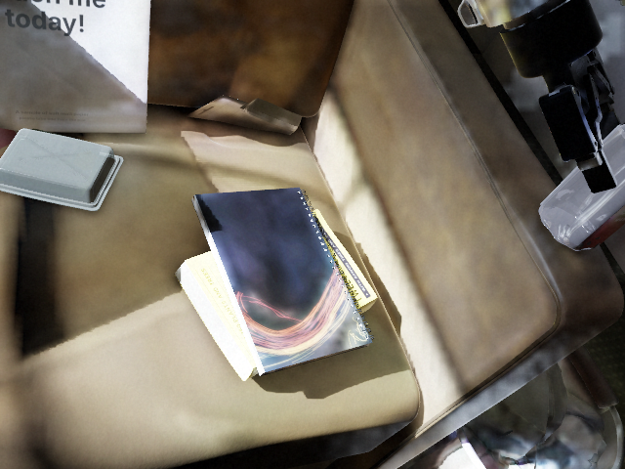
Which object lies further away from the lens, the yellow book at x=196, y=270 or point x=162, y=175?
Point x=162, y=175.

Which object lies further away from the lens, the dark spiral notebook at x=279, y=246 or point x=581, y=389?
Point x=581, y=389.

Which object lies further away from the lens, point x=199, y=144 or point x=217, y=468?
Point x=199, y=144.

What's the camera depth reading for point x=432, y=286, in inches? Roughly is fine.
30 inches.

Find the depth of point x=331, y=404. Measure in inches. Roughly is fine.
28 inches.

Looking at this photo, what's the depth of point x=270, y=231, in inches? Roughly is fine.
29 inches.

